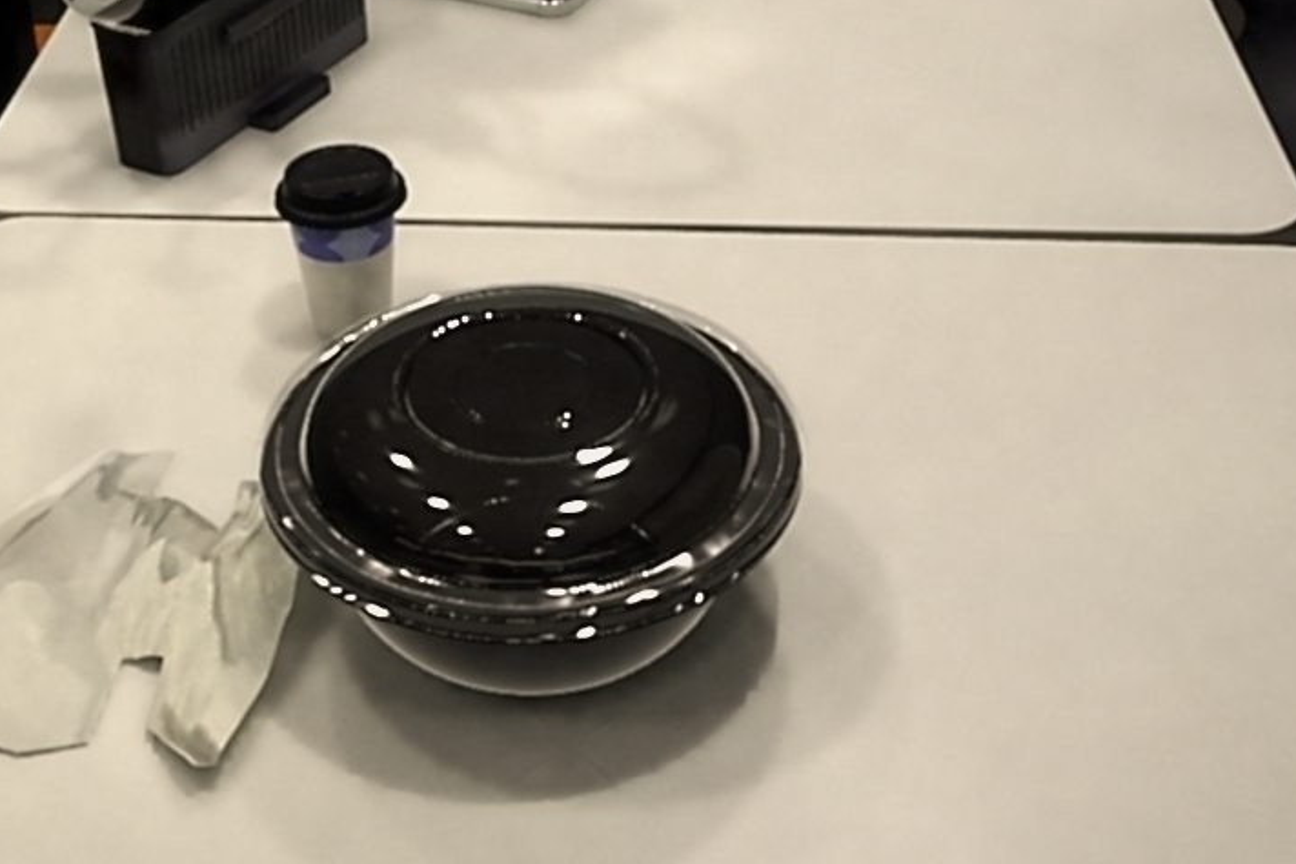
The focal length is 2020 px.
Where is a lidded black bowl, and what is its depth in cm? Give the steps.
Pixel: (521, 515)
Endpoints: (253, 461), (807, 461)
Span in pixels = 807 - 253 = 554 px
True span: about 26.5 cm
Depth = focal length * true span / span in pixels = 2020 * 26.5 / 554 = 96.6 cm
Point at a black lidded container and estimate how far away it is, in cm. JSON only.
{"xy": [628, 655], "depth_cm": 94.3}
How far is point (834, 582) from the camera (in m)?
1.035
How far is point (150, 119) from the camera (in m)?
1.406
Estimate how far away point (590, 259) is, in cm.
130.7
